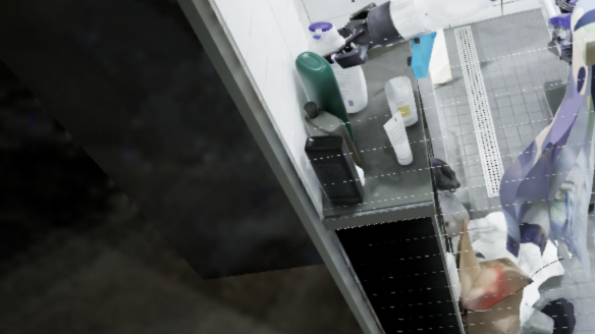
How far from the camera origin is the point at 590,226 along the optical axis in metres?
1.965

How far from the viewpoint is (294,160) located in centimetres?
102.0

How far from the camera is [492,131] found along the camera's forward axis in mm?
2302

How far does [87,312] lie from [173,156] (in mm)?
1044

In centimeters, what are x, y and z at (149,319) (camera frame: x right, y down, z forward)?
(-56.9, 58.5, 233.7)

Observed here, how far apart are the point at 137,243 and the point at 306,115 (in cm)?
166.5

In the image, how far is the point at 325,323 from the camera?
2102 mm

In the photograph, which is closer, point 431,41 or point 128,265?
point 431,41

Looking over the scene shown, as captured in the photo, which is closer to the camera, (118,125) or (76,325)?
(118,125)

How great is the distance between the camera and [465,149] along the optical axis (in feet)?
7.523

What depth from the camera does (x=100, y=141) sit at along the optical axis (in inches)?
67.48

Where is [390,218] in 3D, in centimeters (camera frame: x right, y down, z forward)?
(17.6, 9.7, 114.0)

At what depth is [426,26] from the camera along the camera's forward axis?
101.5cm

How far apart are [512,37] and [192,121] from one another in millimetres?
1573

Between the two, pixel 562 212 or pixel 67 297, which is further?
pixel 67 297

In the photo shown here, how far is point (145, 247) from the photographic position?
2560 millimetres

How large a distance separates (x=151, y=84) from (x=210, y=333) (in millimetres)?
1067
